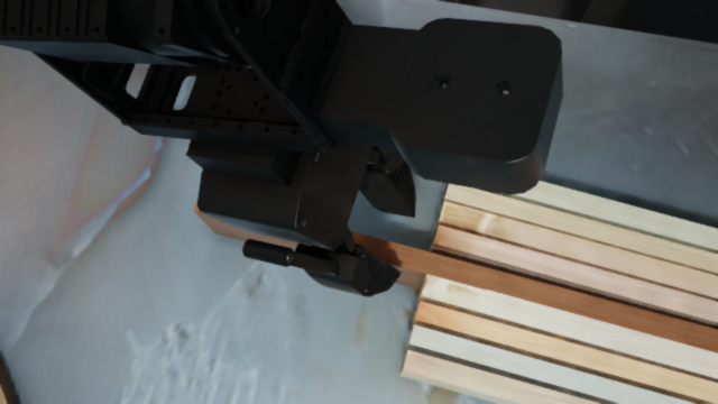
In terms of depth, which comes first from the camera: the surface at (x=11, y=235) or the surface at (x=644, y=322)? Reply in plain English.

The surface at (x=644, y=322), by the look of it.

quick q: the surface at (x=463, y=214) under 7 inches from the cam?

No.

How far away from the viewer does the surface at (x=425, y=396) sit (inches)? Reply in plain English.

Roughly 18 inches.

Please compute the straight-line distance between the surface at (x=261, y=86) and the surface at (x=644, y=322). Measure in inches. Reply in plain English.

roughly 11 inches

